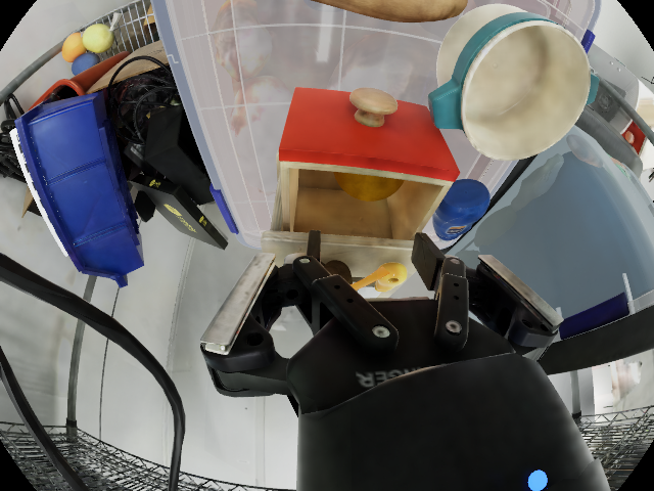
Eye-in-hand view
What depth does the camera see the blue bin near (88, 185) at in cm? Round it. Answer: 27 cm
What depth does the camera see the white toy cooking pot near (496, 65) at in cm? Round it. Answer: 15 cm
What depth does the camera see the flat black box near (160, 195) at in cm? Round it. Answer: 40 cm
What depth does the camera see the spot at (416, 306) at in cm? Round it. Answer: 10 cm
